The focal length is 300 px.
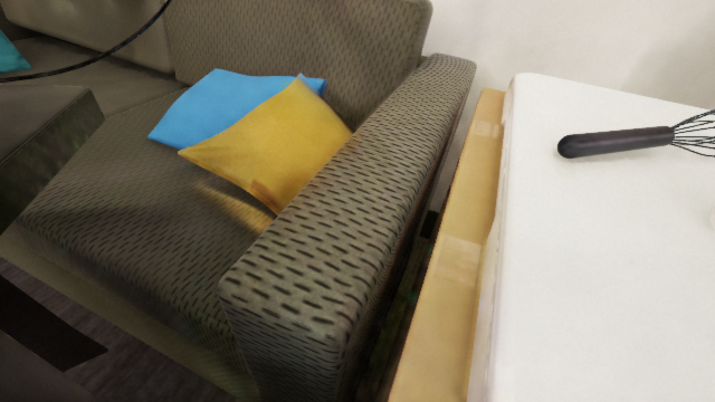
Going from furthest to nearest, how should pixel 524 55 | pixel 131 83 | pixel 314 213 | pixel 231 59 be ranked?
1. pixel 131 83
2. pixel 231 59
3. pixel 524 55
4. pixel 314 213

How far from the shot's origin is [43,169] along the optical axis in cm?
15.8

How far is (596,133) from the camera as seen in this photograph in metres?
0.298

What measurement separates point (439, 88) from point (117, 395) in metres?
0.960

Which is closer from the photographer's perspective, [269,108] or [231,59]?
[269,108]

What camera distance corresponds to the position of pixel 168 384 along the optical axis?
71.2 centimetres

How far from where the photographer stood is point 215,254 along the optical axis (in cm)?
45.2

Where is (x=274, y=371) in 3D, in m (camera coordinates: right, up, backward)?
(-0.082, -0.168, -0.299)

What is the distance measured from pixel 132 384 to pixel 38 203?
47.4cm

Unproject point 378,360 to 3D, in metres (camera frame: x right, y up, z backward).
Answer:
(0.054, -0.420, -0.798)

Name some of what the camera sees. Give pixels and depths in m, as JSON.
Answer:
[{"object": "black whisk", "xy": [575, 147], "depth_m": 0.291}]

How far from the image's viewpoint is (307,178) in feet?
1.512

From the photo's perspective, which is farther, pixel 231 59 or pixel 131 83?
pixel 131 83

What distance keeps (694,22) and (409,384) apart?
0.835 metres

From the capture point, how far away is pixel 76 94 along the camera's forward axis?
0.192 m

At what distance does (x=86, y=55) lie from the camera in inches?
39.35

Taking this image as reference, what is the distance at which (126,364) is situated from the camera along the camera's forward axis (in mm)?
735

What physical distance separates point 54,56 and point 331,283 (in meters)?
1.307
